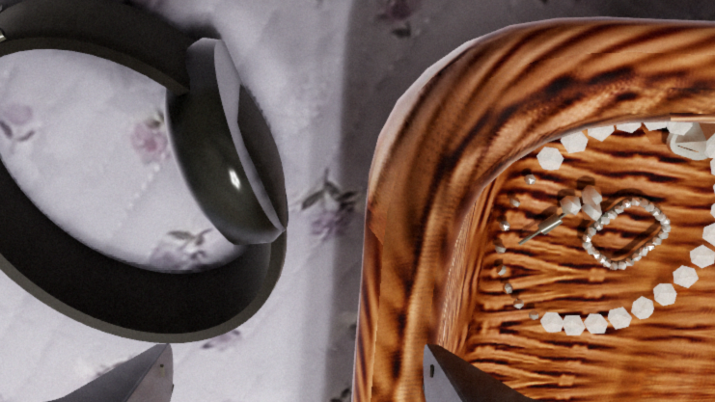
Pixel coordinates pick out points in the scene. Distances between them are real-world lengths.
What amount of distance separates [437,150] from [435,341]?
0.132ft

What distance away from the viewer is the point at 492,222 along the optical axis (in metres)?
0.19

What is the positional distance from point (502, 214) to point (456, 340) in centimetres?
3.5

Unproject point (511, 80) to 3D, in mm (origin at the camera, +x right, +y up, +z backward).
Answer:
(22, 17, -115)

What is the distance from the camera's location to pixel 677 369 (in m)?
0.22

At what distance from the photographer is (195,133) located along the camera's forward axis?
0.480 ft

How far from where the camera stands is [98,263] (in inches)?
7.49

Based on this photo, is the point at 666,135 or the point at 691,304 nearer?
the point at 666,135

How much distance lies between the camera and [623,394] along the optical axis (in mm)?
226

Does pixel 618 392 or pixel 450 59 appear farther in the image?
pixel 618 392

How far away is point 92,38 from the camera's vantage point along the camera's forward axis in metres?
0.14

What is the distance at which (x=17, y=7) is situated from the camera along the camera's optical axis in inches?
6.04

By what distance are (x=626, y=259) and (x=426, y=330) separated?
3.10 inches

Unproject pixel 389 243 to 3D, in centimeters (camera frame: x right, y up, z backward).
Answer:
(0.5, -0.7, -12.8)

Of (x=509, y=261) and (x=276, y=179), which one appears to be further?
(x=509, y=261)

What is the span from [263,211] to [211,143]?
0.057ft

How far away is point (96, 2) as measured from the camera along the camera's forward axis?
0.15 metres
